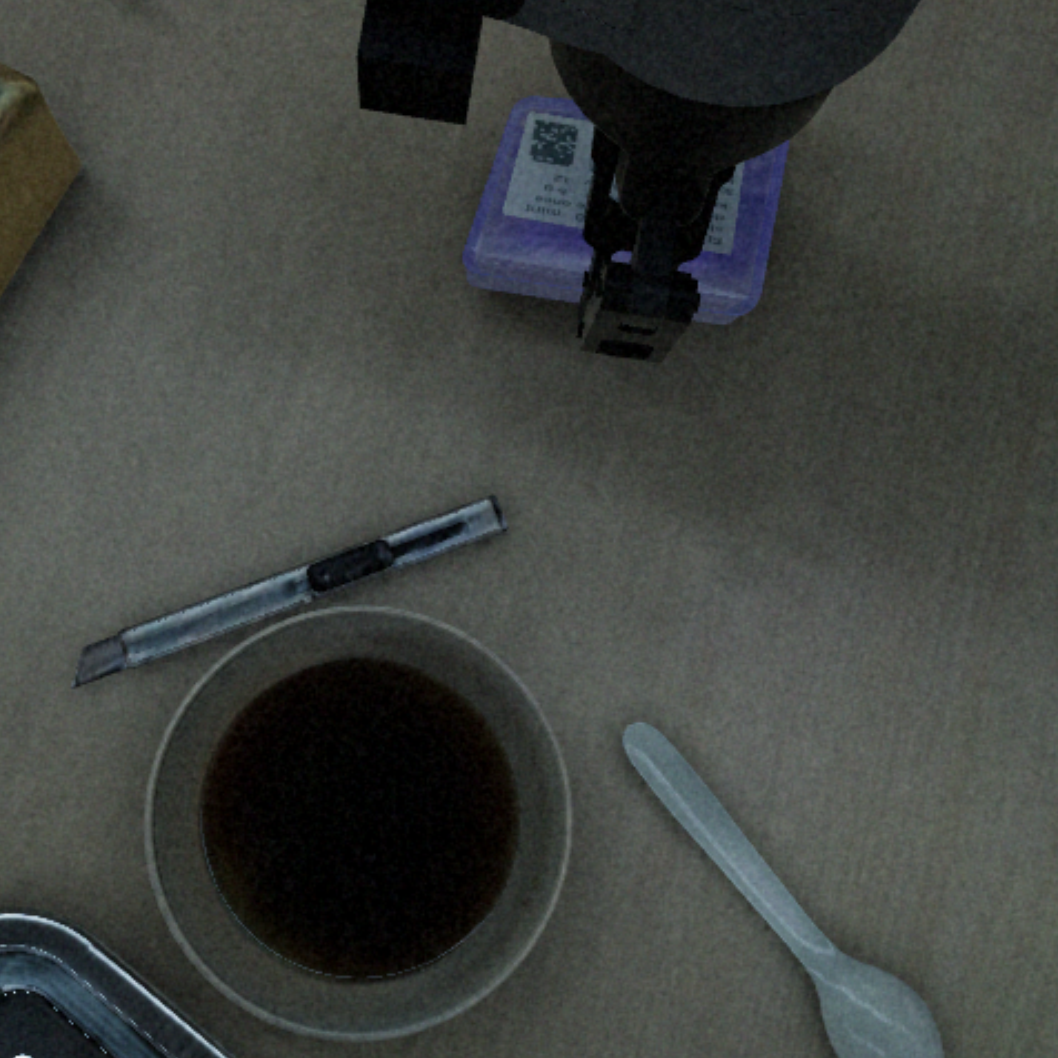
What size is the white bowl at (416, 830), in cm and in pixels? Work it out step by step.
Physical size ≈ 12.0 cm
Edge pixels: (358, 606), (358, 1041)
Size in the image = 1041 - 606 = 435 px
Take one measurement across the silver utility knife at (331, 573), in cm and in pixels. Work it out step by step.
Physical size ≈ 14.5 cm
Edge pixels: (75, 668), (502, 511)
Size in the image = √((502 - 75)² + (668 - 511)²) = 455 px
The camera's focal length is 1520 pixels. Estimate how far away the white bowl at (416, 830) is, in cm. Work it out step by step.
Distance = focal length × physical size / size in the image = 1520 × 12.0 / 435 = 41.9 cm
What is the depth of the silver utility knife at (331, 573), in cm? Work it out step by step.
Distance = focal length × physical size / size in the image = 1520 × 14.5 / 455 = 48.4 cm
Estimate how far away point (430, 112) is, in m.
0.352
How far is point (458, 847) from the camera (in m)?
0.461
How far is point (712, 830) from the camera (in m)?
0.481
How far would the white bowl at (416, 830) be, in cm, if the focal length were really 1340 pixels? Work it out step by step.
Distance = focal length × physical size / size in the image = 1340 × 12.0 / 435 = 37.0 cm
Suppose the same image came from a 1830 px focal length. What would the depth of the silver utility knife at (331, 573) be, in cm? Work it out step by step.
Distance = focal length × physical size / size in the image = 1830 × 14.5 / 455 = 58.3 cm
